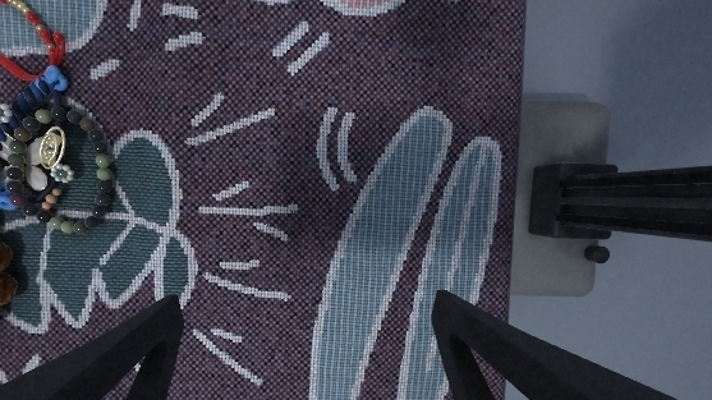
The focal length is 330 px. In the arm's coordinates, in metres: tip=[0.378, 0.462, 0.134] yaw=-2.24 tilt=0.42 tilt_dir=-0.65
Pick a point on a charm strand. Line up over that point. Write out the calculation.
Charm strand: pixel (50, 159)
Where the gripper would land: (307, 255)
Error right in the image ≈ -0.147 m
Error up in the image ≈ 0.061 m
Image right, in the arm's axes = (cos(yaw), sin(yaw)) = (cos(-2.24), sin(-2.24)) = (-0.620, -0.784)
Image up, in the arm's axes = (-sin(yaw), cos(yaw)) = (0.784, -0.620)
Move = error right × image right + error up × image up = -0.147 × (-0.620, -0.784) + 0.061 × (0.784, -0.620) = (0.139, 0.077) m
Goal = tip + move = (0.378, 0.462) + (0.139, 0.077) = (0.517, 0.539) m
Length of the move = √(0.139² + 0.077²) = 0.159 m
Lined up to begin with (within 0.02 m)? 0.159 ≥ 0.02, so no
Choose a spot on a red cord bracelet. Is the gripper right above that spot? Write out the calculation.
Red cord bracelet: pixel (26, 10)
Where the gripper would land: (307, 255)
Error right in the image ≈ -0.162 m
Error up in the image ≈ 0.147 m
Image right, in the arm's axes = (cos(yaw), sin(yaw)) = (cos(-2.24), sin(-2.24)) = (-0.620, -0.784)
Image up, in the arm's axes = (-sin(yaw), cos(yaw)) = (0.784, -0.620)
Move = error right × image right + error up × image up = -0.162 × (-0.620, -0.784) + 0.147 × (0.784, -0.620) = (0.216, 0.036) m
Goal = tip + move = (0.378, 0.462) + (0.216, 0.036) = (0.594, 0.498) m
Length of the move = √(0.216² + 0.036²) = 0.219 m
Lined up (within 0.02 m)? 0.219 ≥ 0.02, so no
